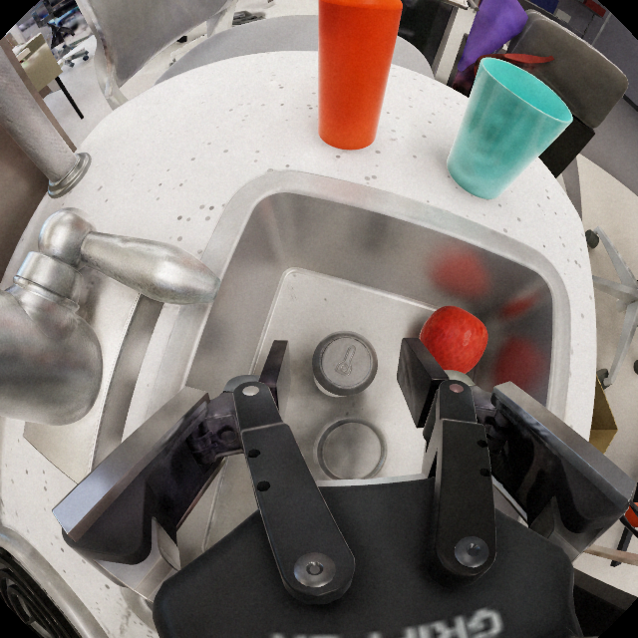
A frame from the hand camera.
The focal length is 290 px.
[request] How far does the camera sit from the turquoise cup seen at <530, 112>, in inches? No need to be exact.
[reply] roughly 3 in
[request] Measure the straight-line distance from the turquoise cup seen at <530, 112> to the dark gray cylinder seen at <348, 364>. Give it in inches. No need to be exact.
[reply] roughly 5 in
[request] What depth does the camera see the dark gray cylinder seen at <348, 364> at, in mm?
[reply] roughly 120 mm
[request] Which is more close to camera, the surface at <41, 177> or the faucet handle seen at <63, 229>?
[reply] the faucet handle seen at <63, 229>
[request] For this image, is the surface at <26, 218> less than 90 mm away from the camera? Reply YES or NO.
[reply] NO
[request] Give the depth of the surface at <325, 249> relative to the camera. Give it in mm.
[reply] roughly 164 mm
